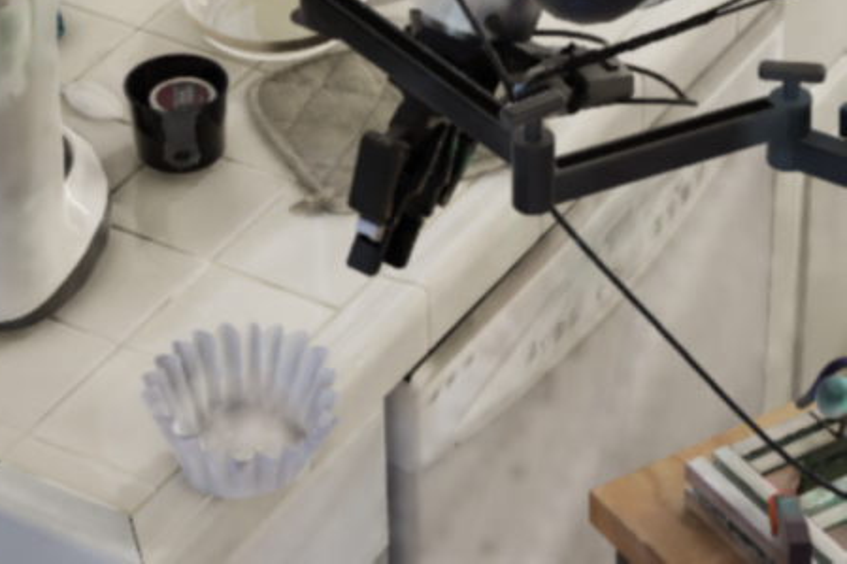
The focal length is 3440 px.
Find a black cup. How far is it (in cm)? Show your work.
Location: (191, 146)
Endpoints: (175, 53), (175, 173)
Apparent size = 173 - 53 = 120 px
Real size ≈ 9.4 cm
Depth = focal length * real size / apparent size = 3440 * 9.4 / 120 = 269.5 cm
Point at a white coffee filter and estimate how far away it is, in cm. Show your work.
Location: (227, 389)
Endpoints: (212, 334), (295, 480)
Apparent size = sqrt((295 - 212)^2 + (480 - 334)^2) = 168 px
Real size ≈ 11.5 cm
Depth = focal length * real size / apparent size = 3440 * 11.5 / 168 = 235.5 cm
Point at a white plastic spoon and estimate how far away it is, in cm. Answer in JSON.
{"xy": [87, 104], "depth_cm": 262.5}
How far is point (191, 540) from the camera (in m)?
2.25
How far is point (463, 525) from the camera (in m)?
2.61
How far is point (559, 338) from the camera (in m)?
2.64
